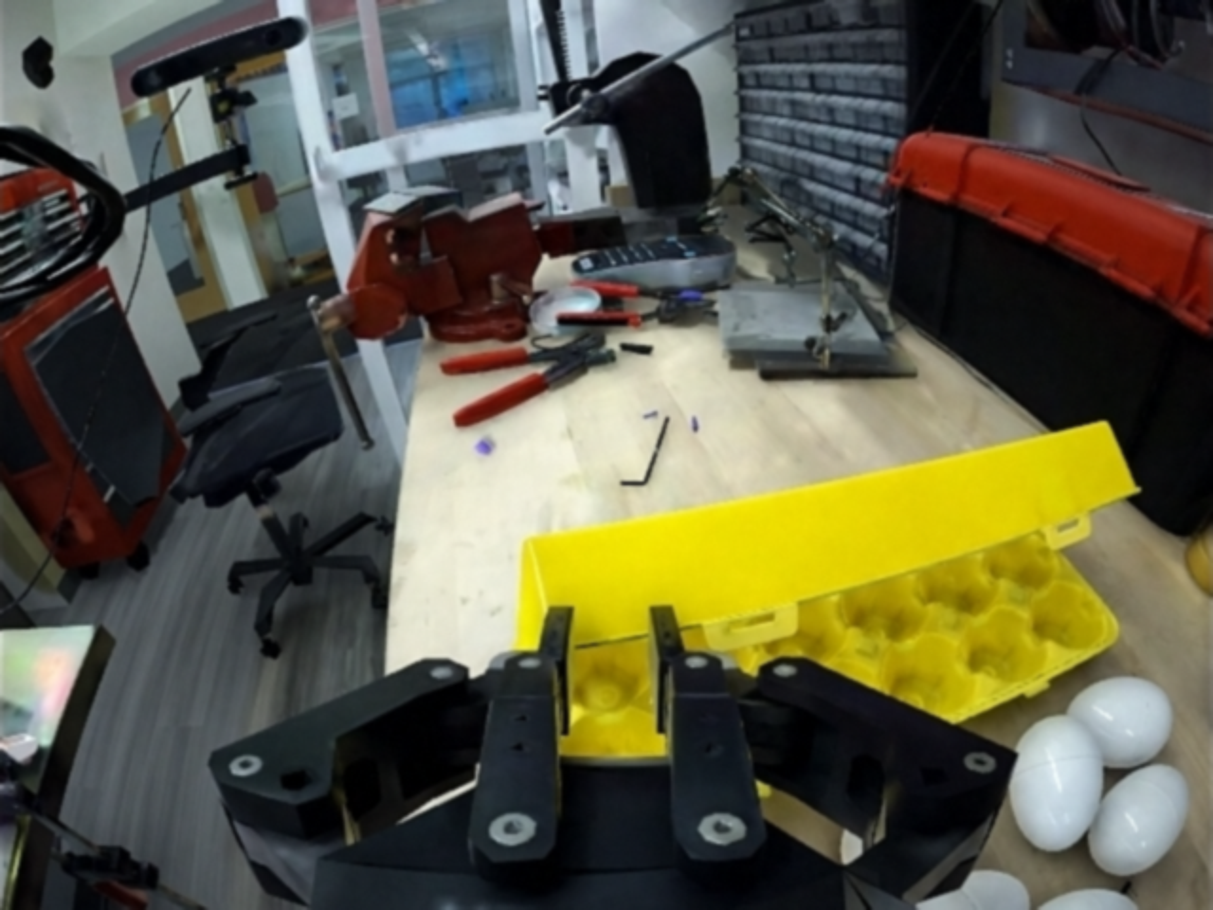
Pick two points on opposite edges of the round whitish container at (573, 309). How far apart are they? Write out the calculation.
Actual span: about 8.0 cm
Opposite edges: (530, 318), (600, 304)
Span in pixels = sqrt((600 - 530)^2 + (318 - 304)^2) = 71 px
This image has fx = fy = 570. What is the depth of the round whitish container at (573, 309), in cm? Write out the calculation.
Depth = focal length * actual span / span in pixels = 570 * 8.0 / 71 = 64.2 cm
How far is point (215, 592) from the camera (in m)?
1.551
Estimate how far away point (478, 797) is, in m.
0.064
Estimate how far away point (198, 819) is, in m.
0.926
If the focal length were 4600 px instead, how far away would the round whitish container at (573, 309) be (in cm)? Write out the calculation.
Depth = focal length * actual span / span in pixels = 4600 * 8.0 / 71 = 518.3 cm
